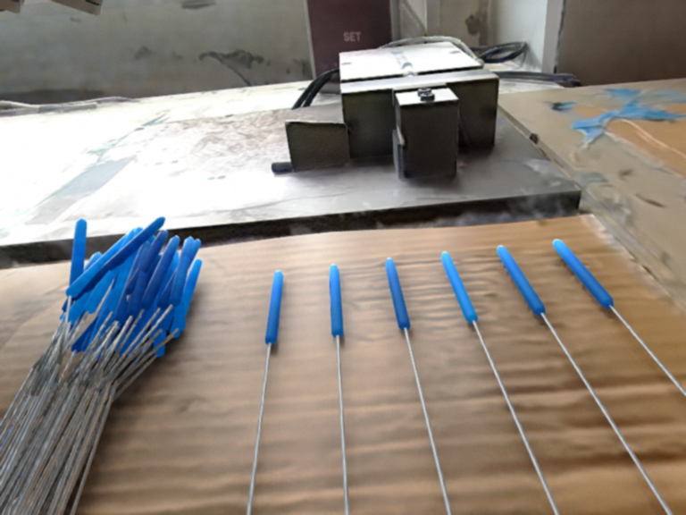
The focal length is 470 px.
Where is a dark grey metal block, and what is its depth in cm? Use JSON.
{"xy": [422, 140], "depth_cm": 25.7}
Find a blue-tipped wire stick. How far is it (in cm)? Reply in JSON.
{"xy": [271, 327], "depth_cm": 17.1}
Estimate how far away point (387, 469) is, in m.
0.125
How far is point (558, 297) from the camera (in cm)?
17.7
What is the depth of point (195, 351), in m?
0.171
